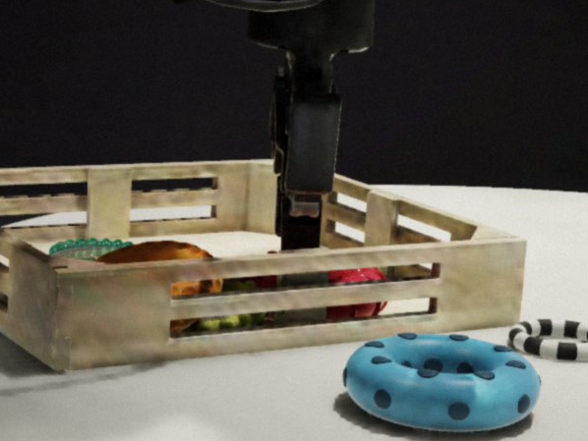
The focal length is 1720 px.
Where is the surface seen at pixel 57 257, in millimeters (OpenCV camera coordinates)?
(-125, 20, 903)

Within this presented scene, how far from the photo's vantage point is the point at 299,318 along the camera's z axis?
3.156 feet

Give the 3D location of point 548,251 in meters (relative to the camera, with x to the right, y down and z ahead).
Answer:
(0.185, 0.023, 1.247)

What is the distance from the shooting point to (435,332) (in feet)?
3.288

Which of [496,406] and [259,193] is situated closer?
[496,406]

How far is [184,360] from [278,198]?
0.609ft

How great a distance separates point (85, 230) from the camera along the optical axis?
3.871ft

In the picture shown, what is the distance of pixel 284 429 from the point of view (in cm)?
81.5

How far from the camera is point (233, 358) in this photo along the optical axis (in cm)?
92.9

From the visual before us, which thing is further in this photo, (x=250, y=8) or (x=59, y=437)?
(x=250, y=8)

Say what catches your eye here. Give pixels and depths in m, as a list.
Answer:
- striped ring (571, 329): 1.009 m
- blue ring (469, 397): 0.813 m
- wooden box (56, 309): 0.875 m

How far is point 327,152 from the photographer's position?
0.977 m

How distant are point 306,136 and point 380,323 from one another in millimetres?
115

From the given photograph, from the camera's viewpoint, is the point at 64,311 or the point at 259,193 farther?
the point at 259,193

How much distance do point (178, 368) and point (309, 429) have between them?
112mm

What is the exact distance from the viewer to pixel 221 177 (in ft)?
4.020

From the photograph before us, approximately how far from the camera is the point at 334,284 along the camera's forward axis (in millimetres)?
965
